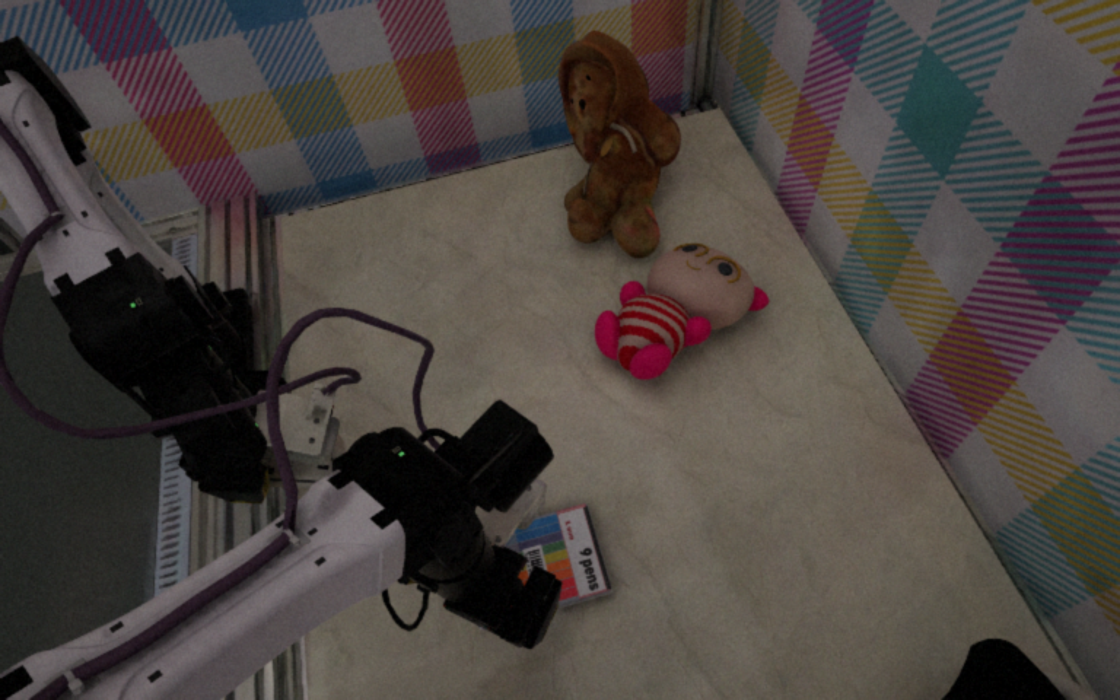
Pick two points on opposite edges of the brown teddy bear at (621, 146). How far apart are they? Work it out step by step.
Real size ≈ 26.5 cm
Endpoints: (616, 39), (626, 253)
Apparent size = √((626 - 616)² + (253 - 39)²) = 214 px
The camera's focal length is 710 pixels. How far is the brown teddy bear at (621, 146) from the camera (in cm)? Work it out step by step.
Distance from the camera = focal length × real size / apparent size = 710 × 26.5 / 214 = 87.9 cm
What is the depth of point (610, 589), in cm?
72.4
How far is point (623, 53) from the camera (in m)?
0.892
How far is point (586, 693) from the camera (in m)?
0.686
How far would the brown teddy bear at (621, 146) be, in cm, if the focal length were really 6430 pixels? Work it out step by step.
Distance from the camera = focal length × real size / apparent size = 6430 × 26.5 / 214 = 796.2 cm
